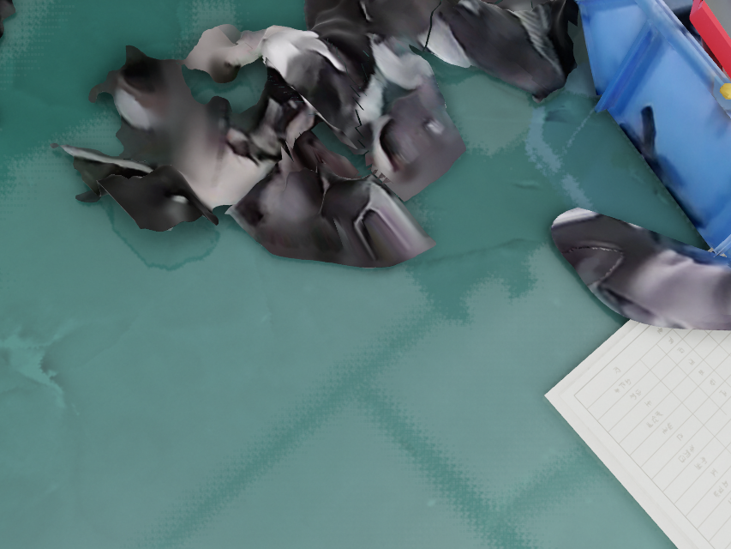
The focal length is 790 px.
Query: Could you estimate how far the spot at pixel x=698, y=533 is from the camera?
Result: Approximately 0.330m.
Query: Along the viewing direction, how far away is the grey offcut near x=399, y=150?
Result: Approximately 0.392m.
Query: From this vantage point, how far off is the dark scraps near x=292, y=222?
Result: Approximately 0.367m.
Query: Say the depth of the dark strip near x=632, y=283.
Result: Approximately 0.372m.
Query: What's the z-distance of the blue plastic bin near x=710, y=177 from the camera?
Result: Approximately 0.383m.
